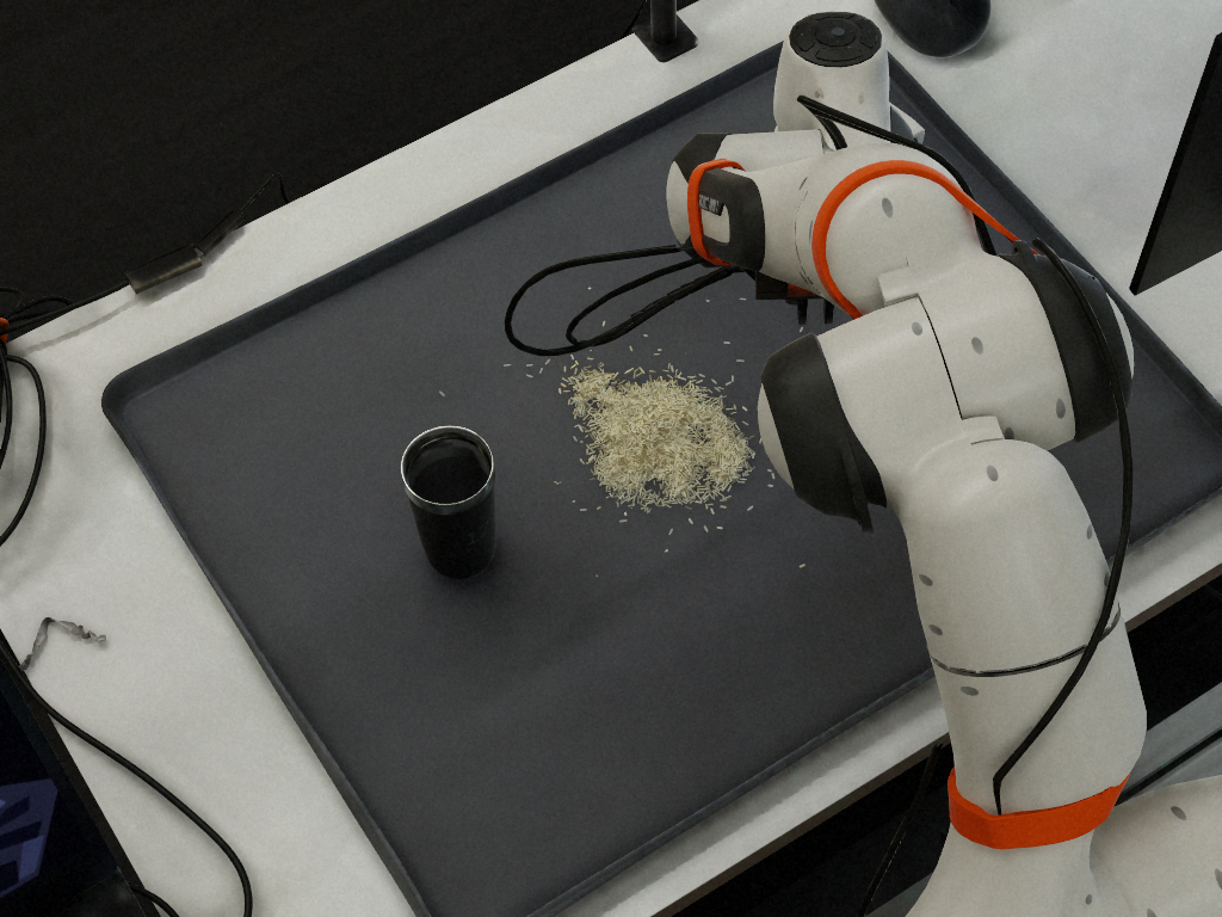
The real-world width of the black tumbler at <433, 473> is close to 0.07 m.
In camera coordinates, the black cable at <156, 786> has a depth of 1.76 m.
